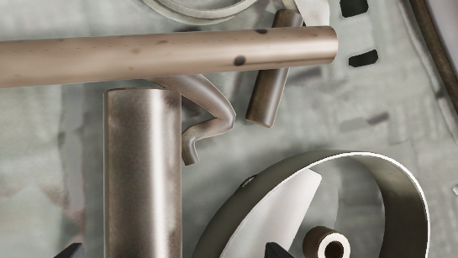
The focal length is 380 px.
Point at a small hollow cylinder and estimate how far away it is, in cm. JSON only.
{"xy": [323, 250], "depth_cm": 20.6}
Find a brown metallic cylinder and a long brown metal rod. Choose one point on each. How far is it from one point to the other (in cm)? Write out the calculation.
Brown metallic cylinder: pixel (128, 195), depth ≈ 16.5 cm
Long brown metal rod: pixel (146, 53), depth ≈ 16.2 cm
Gap across the image ≈ 6.2 cm
Depth gap = 16.5 - 16.2 = 0.3 cm
Straight-line distance = √(gap across the image² + depth gap²) = √(6.2² + 0.3²) = 6.2 cm
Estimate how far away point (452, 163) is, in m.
0.252
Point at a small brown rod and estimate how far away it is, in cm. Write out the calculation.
Pixel: (260, 109)
Opposite edges: (252, 89), (280, 98)
Apparent size = √((280 - 252)² + (98 - 89)²) = 29 px
Real size ≈ 1.6 cm
Depth = focal length · real size / apparent size = 380 · 1.6 / 29 = 21.0 cm
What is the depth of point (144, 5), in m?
0.193
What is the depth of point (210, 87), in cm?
19.3
